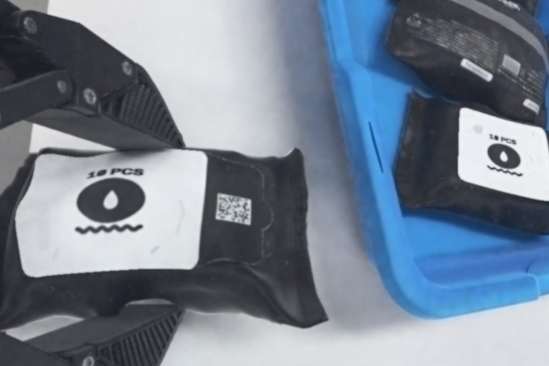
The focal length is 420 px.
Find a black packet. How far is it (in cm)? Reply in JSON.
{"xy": [40, 231], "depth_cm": 14.9}
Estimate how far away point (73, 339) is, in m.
0.127
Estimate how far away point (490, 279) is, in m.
0.197
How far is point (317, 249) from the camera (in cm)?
24.7
